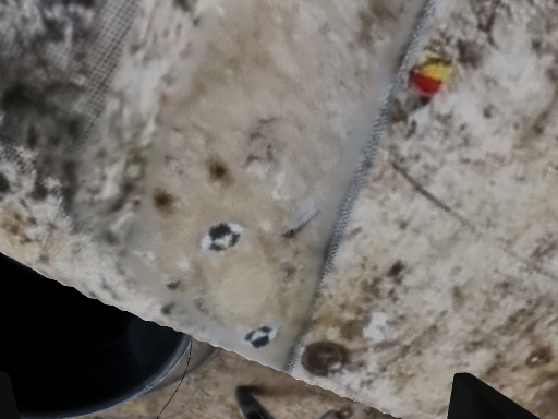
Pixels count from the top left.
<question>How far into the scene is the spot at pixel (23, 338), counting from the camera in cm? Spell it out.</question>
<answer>Fifty-four centimetres</answer>
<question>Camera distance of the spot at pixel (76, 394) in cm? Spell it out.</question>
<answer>Fifty centimetres</answer>
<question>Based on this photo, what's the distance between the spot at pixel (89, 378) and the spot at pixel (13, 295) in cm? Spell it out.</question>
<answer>Fourteen centimetres</answer>
